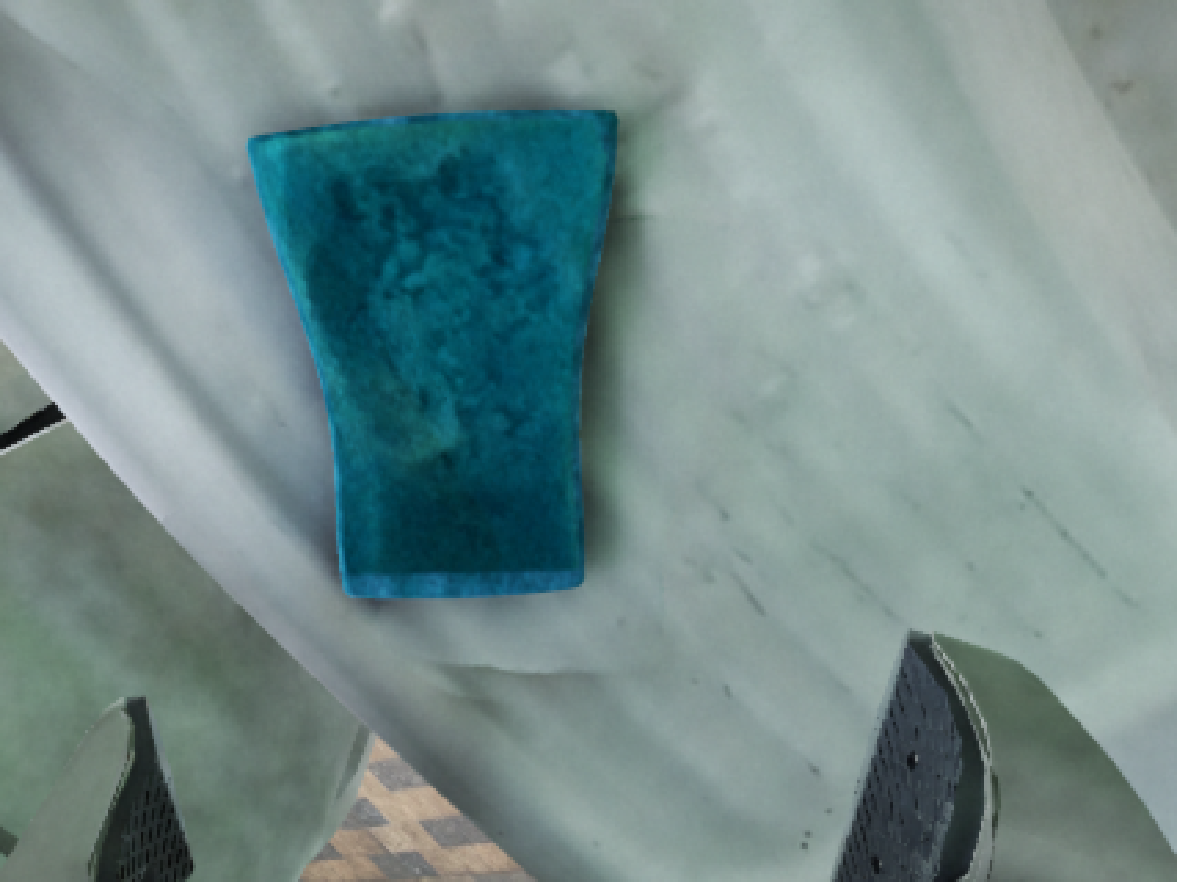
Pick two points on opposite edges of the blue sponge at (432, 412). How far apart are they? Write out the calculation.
Actual span ~ 11.4 cm
Opposite edges: (432, 113), (432, 598)
Span in pixels = 598 - 113 = 485 px
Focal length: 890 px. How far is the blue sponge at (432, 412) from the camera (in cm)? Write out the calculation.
Distance from the camera = focal length * actual span / span in pixels = 890 * 11.4 / 485 = 20.9 cm
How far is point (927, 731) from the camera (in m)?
0.09
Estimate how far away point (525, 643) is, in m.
0.25
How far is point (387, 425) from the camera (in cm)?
21.4
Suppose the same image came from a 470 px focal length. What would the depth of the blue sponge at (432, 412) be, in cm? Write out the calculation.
Distance from the camera = focal length * actual span / span in pixels = 470 * 11.4 / 485 = 11.0 cm
